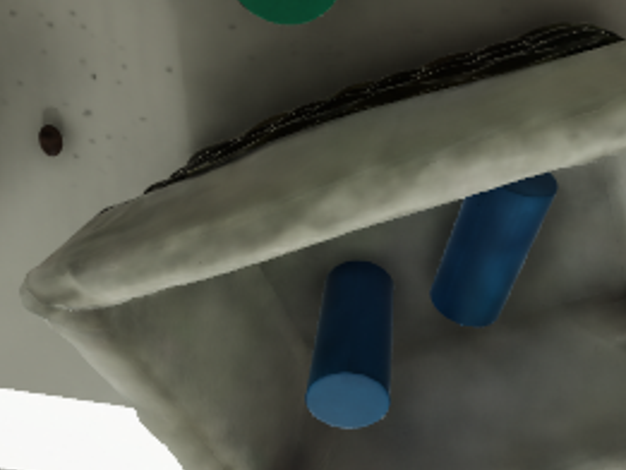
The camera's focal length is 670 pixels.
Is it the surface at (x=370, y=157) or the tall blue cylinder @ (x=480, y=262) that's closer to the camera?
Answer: surface at (x=370, y=157)
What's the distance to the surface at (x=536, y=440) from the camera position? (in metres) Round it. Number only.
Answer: 0.23
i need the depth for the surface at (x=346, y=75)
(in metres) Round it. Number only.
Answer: 0.23
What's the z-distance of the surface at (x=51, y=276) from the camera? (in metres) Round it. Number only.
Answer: 0.18
